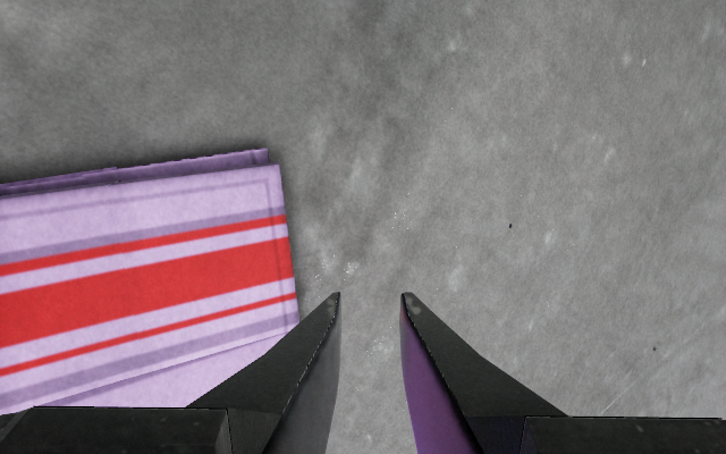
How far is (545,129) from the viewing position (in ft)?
1.123

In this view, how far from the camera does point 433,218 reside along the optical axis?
30.5 cm

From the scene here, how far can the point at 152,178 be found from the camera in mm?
211

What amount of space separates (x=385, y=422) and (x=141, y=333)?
159 mm

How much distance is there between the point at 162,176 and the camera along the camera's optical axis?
21.4 cm

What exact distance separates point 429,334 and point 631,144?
0.356m

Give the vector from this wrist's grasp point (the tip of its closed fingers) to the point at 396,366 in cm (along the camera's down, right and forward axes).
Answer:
(6.1, 1.8, 17.4)

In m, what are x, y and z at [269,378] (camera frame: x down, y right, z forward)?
(0.025, -0.016, 0.086)

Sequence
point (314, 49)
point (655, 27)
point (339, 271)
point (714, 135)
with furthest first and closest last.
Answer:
1. point (714, 135)
2. point (655, 27)
3. point (339, 271)
4. point (314, 49)

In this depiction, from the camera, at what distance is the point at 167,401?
22.7 centimetres

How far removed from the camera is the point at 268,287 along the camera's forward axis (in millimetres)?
241

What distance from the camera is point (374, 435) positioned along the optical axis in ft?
1.003

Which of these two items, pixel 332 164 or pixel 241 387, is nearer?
pixel 241 387

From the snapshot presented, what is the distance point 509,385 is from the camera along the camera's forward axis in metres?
0.084

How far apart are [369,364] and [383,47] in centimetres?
17.7

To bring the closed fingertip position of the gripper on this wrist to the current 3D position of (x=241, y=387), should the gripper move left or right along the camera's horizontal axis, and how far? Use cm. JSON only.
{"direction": "left", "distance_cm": 2.2}

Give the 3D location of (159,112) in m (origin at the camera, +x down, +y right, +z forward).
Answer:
(-0.049, -0.088, 0.221)

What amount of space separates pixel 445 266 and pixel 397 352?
6.0cm

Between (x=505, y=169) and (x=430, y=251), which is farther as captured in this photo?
(x=505, y=169)

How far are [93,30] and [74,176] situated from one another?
0.059 metres

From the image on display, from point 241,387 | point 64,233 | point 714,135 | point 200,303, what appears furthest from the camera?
point 714,135

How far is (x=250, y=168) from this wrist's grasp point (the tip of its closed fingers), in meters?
0.121

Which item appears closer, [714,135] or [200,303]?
[200,303]

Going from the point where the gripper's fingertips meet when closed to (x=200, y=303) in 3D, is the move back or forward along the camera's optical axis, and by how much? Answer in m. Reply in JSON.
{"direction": "forward", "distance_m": 0.093}

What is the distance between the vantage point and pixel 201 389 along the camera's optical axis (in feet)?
0.767

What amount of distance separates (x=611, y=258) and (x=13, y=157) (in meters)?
0.390

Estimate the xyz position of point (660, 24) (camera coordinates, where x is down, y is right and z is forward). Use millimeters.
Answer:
(-154, 226, 390)
